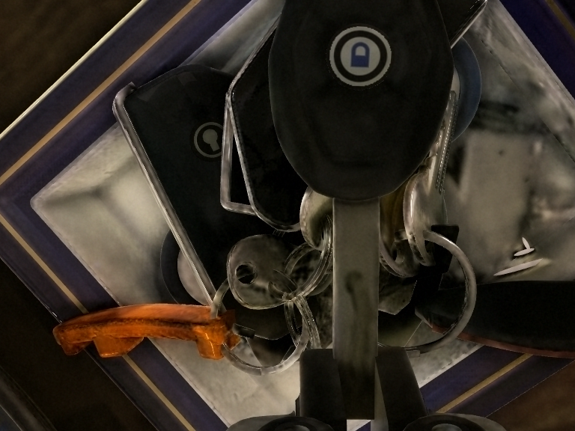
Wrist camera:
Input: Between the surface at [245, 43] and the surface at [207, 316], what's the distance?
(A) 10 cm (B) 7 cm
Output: B
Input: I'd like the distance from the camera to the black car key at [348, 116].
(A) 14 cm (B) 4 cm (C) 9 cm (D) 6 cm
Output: A
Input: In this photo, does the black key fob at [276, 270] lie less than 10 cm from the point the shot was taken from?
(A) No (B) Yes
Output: A
